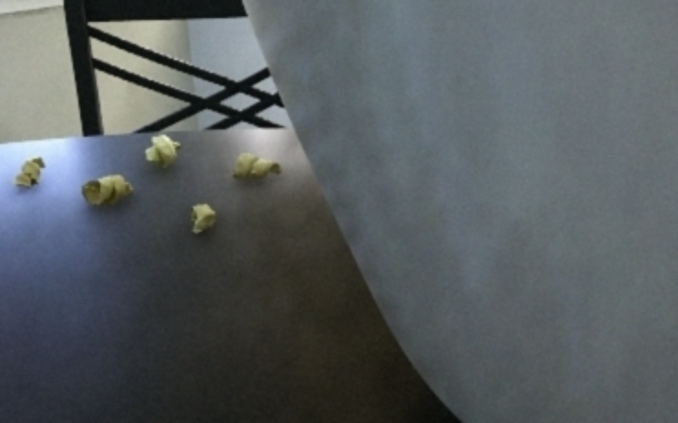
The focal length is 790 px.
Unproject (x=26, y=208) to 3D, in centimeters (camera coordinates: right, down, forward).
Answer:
(-19.8, -0.2, 49.8)

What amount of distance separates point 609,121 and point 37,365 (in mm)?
251

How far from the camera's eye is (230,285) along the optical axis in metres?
0.360

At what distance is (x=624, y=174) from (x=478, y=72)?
26mm

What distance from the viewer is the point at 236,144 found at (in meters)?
0.639

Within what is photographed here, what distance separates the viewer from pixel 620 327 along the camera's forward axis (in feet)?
0.439

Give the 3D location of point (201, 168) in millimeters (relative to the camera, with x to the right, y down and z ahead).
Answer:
(-100, -32, 570)

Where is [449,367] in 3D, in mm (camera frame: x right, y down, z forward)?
(25, 35, 182)

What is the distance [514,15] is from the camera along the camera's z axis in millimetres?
109

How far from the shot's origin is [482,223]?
0.453 feet

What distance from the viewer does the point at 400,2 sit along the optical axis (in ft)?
0.397

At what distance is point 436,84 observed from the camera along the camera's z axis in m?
0.126

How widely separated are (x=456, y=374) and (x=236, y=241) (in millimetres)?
250

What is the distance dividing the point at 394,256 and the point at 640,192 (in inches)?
2.60

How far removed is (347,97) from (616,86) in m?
0.055

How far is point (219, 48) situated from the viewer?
6.668ft

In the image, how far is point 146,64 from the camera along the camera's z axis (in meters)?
1.789

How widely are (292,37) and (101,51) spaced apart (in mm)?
1530
